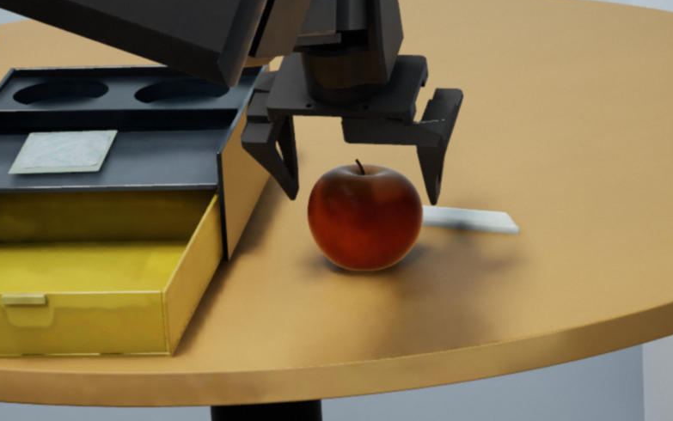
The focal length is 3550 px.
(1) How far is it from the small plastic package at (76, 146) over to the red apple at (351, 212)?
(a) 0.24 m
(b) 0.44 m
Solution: a
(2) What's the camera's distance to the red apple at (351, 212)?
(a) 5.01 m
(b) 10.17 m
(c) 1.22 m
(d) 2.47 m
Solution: d
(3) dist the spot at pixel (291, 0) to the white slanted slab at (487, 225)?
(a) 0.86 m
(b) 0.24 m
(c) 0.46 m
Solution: c
